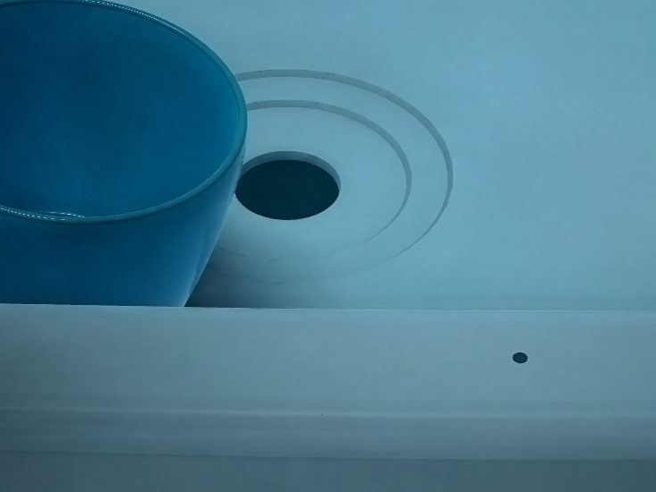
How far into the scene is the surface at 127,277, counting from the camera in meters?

0.568

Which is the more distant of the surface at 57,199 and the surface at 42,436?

surface at 57,199

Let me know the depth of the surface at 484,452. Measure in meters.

0.502

